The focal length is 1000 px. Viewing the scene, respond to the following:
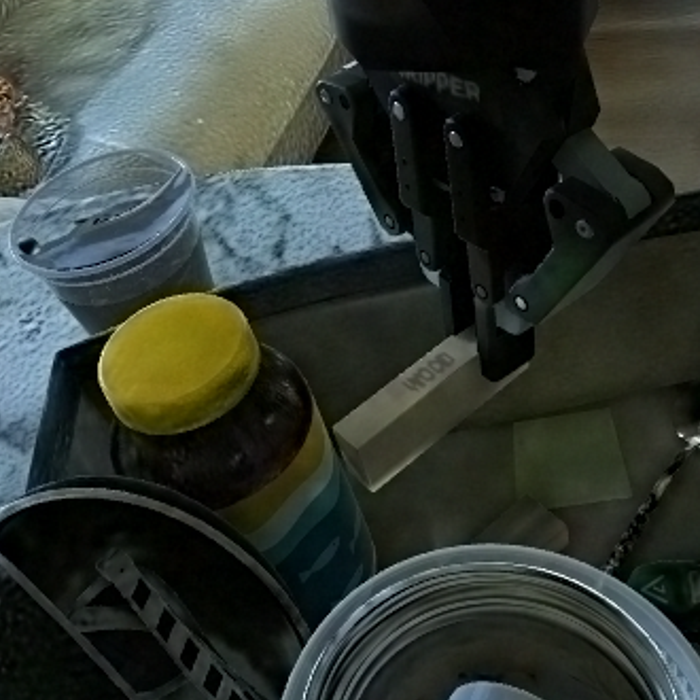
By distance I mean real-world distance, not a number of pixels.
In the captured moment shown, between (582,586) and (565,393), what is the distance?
219mm

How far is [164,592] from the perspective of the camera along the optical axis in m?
0.363

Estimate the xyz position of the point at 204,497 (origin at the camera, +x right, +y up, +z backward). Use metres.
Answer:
(-0.050, -0.051, -0.348)

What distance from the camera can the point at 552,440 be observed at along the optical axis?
1.563ft

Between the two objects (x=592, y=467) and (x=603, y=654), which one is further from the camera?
(x=592, y=467)

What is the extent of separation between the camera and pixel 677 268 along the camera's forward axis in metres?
0.433

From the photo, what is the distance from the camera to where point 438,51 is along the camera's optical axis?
0.796 ft

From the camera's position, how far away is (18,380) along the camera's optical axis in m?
0.600

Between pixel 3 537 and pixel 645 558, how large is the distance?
0.261 meters

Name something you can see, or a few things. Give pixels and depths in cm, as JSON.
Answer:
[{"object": "wooden block", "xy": [450, 393], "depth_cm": 34.0}, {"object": "green sticky note", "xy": [548, 463], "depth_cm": 46.8}, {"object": "round container", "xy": [544, 635], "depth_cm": 29.3}, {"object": "cup", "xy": [141, 175], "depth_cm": 52.6}, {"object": "toy car", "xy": [673, 584], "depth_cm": 40.3}]

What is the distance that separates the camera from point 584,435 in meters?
0.474

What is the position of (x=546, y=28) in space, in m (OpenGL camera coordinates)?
(0.048, 0.079, -0.241)

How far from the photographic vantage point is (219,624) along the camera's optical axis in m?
0.390

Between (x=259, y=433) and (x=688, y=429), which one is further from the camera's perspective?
(x=688, y=429)

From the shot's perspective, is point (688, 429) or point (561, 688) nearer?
point (561, 688)

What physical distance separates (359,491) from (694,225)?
19.7 cm

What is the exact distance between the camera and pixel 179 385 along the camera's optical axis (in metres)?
0.334

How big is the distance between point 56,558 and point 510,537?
0.190 m
